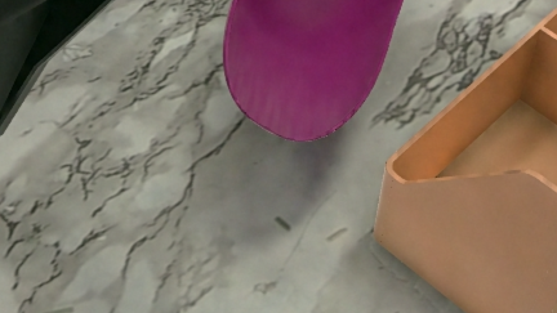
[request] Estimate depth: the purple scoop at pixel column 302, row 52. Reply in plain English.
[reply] Its depth is about 48 centimetres.
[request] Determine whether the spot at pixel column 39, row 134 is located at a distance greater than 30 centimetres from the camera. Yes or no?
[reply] Yes.
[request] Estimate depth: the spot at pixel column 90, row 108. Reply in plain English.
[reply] The depth is 47 centimetres.
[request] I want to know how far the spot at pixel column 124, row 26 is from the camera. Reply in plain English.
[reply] Looks like 50 centimetres.
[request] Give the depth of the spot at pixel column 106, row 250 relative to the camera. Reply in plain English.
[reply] That's 44 centimetres.
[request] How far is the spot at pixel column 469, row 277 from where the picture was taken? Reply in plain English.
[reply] Estimated at 41 centimetres.
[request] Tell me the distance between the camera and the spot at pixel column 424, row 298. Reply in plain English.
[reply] It's roughly 43 centimetres from the lens.
